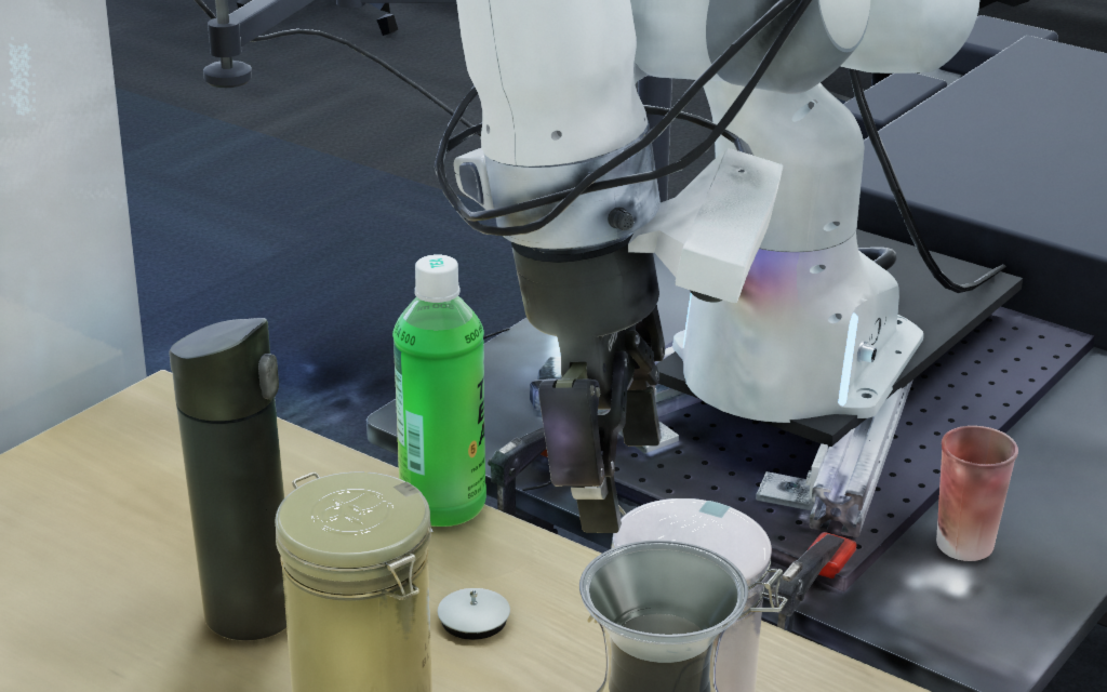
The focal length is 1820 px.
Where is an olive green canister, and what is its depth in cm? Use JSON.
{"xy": [333, 635], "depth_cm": 108.2}
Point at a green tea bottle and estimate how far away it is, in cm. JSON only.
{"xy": [434, 378], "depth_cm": 130.8}
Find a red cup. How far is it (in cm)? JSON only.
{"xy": [976, 513], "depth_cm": 133.3}
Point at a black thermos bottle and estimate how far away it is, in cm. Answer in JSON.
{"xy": [228, 453], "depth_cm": 117.6}
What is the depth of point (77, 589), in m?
1.303
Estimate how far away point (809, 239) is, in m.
1.361
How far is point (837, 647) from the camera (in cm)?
129.7
